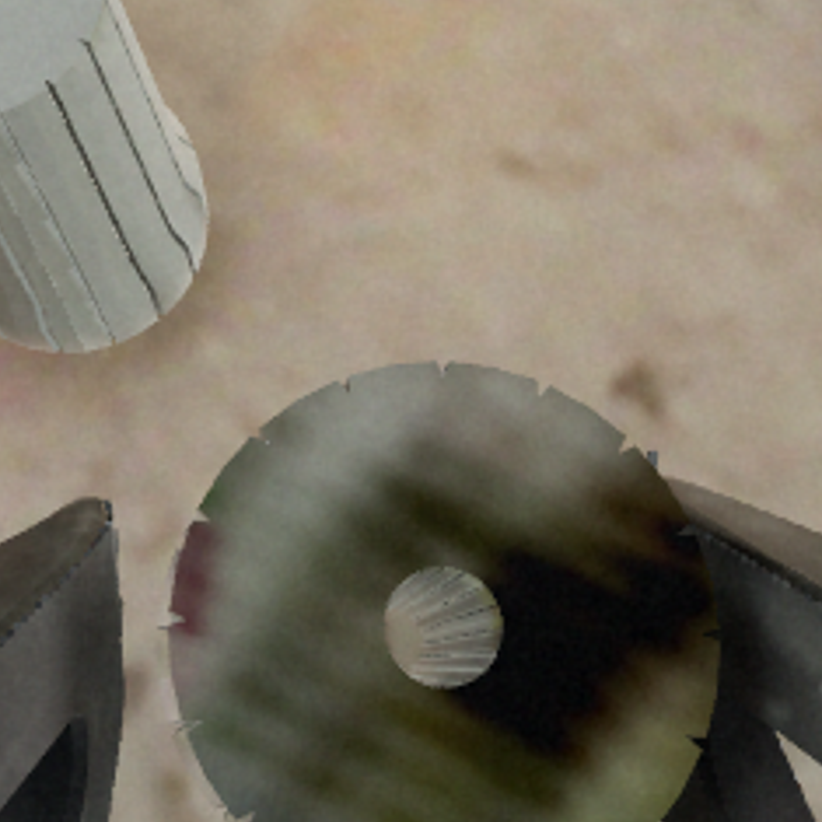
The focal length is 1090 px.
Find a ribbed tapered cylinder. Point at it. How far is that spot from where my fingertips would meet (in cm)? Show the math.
Where the fingertips would meet: pixel (373, 551), depth ≈ 9.2 cm
Ribbed tapered cylinder: pixel (271, 585), depth ≈ 6.5 cm
Ahead = object depth − fingertip depth = 6.5 − 9.2 = -2.7 cm
Right of the fingertips ≈ -0.8 cm
Down from the fingertips ≈ -0.1 cm
Straight-line distance = √(ahead² + right² + down²) = √((-2.7)² + (-0.8)² + (-0.1)²) = 2.8 cm
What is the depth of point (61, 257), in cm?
11.1
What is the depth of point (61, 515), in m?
0.08
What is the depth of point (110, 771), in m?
0.08
